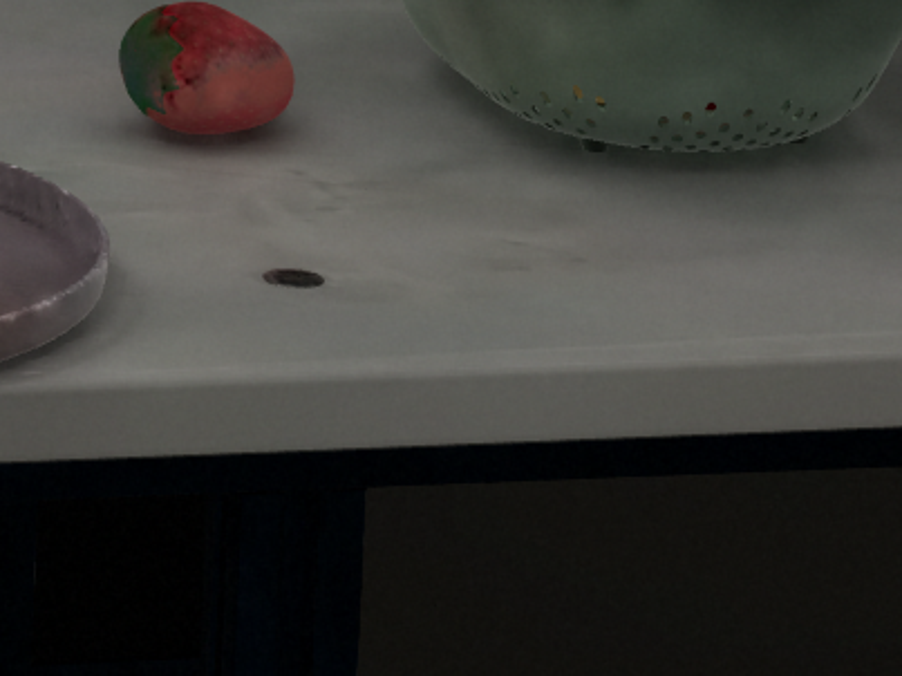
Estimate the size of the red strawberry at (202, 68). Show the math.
True span ≈ 6.2 cm
Endpoints: (120, 68), (293, 68)
Span in pixels = 293 − 120 = 173 px
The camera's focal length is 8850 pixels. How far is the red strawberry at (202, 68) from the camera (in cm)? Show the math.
Distance = focal length × true span ÷ span in pixels = 8850 × 6.2 ÷ 173 = 317.2 cm
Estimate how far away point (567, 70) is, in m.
3.13
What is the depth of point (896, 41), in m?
3.16
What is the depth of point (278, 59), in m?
3.17
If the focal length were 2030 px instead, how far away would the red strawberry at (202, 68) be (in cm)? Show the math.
Distance = focal length × true span ÷ span in pixels = 2030 × 6.2 ÷ 173 = 72.8 cm
